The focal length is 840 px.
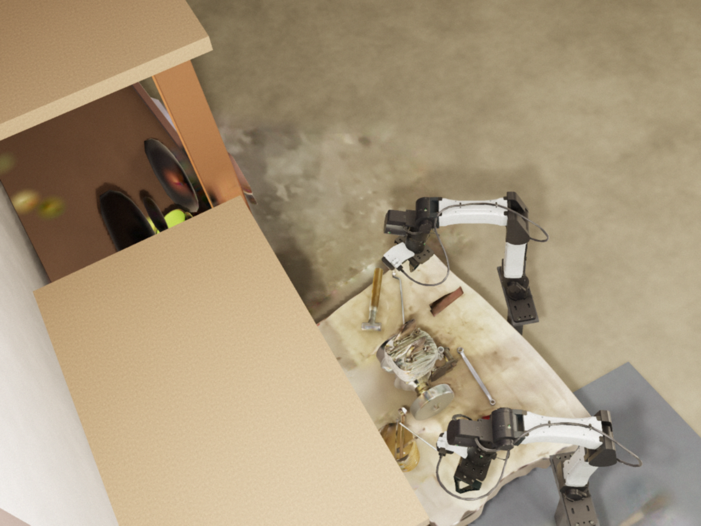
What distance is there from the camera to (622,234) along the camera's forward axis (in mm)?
3092

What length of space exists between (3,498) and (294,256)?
213.0cm

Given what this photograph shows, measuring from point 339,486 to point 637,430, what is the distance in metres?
1.386

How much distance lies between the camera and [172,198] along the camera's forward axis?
259.6 centimetres

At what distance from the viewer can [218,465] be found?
1.712 m

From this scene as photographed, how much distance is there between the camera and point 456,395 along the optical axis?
245.0 cm

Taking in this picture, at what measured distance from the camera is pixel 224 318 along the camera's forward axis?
6.226 ft

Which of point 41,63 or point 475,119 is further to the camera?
point 475,119

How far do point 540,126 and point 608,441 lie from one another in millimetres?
1822

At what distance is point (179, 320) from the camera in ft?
6.252

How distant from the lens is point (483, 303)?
2.595m

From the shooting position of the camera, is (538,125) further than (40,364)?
Yes

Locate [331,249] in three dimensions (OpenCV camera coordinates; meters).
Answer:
(-0.073, -0.050, 3.169)

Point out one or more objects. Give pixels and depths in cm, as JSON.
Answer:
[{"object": "hammer", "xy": [376, 293], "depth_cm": 263.0}, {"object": "grey small engine", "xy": [413, 374], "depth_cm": 228.1}, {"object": "reddish brown flat strip", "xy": [438, 305], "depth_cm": 259.4}]

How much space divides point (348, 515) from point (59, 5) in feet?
4.235

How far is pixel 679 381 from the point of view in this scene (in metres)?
2.766

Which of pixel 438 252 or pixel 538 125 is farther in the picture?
pixel 538 125

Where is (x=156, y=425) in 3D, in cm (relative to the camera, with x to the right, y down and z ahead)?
(-40.8, 34.1, 177.2)
